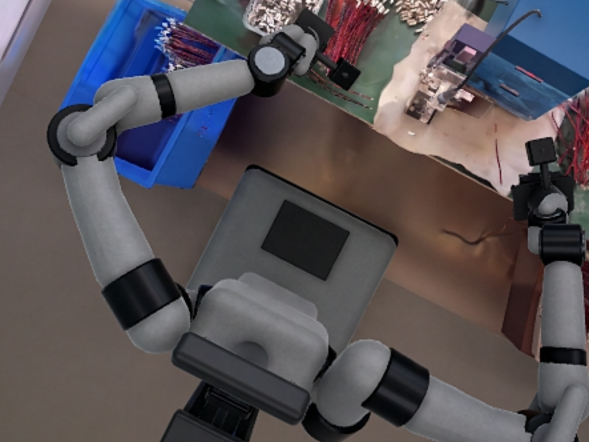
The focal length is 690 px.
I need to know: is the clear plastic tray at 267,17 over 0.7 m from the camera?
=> yes
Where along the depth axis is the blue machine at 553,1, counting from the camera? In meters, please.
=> about 1.000 m
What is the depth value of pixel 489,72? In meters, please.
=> about 1.160 m
